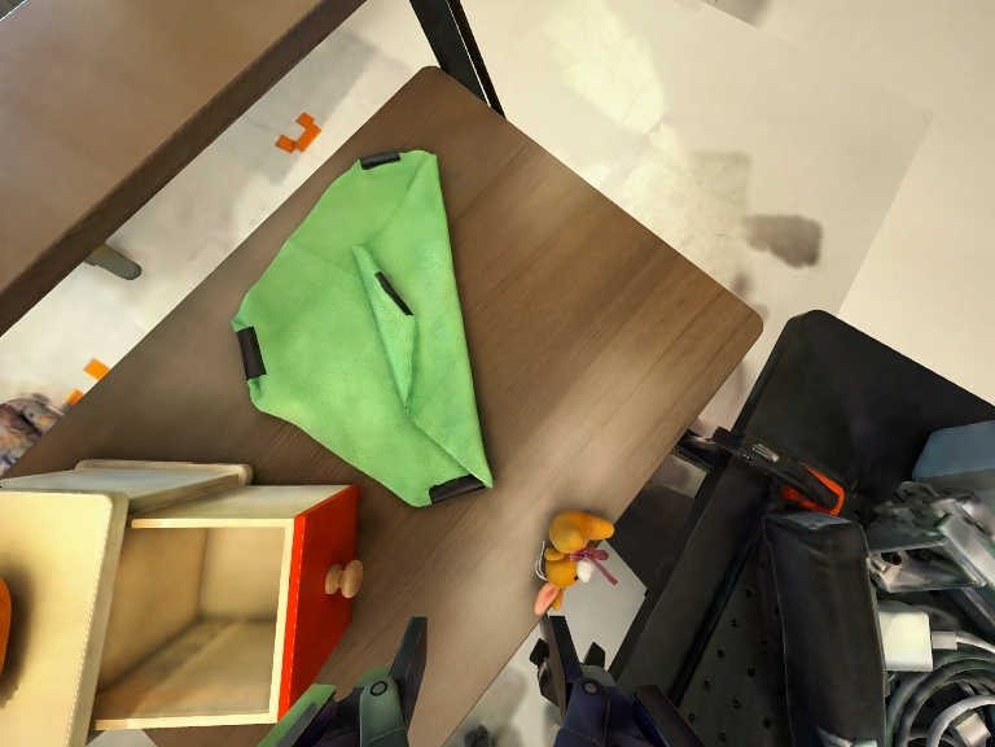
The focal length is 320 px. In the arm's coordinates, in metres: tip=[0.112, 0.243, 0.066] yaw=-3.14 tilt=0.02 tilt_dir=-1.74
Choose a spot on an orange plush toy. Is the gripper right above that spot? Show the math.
Orange plush toy: at (575, 555)
Going straight down, the gripper lands at: (492, 535)
Offset right in the image ≈ 0.065 m
Offset up in the image ≈ -0.002 m
Image right, in the arm's axes = (cos(yaw), sin(yaw)) = (cos(-3.14), sin(-3.14)) = (-1.000, -0.002)
Image up, in the arm's axes = (-sin(yaw), cos(yaw)) = (0.002, -1.000)
Move = offset right × image right + offset up × image up = 0.065 × (-1.000, -0.002) + (-0.002) × (0.002, -1.000) = (-0.065, 0.002) m
Goal = tip + move = (0.112, 0.243) + (-0.065, 0.002) = (0.047, 0.245) m
Length of the move = √((-0.065)² + 0.002²) = 0.065 m
Lined up (within 0.02 m)? 0.065 ≥ 0.02, so no
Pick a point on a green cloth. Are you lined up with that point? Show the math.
Green cloth: at (318, 348)
Going straight down, the gripper lands at: (492, 535)
Offset right in the image ≈ -0.166 m
Offset up in the image ≈ 0.169 m
Image right, in the arm's axes = (cos(yaw), sin(yaw)) = (cos(-3.14), sin(-3.14)) = (-1.000, -0.002)
Image up, in the arm's axes = (-sin(yaw), cos(yaw)) = (0.002, -1.000)
Move = offset right × image right + offset up × image up = -0.166 × (-1.000, -0.002) + 0.169 × (0.002, -1.000) = (0.166, -0.169) m
Goal = tip + move = (0.112, 0.243) + (0.166, -0.169) = (0.278, 0.074) m
Length of the move = √(0.166² + (-0.169)²) = 0.237 m
Lined up (within 0.02 m)? 0.237 ≥ 0.02, so no
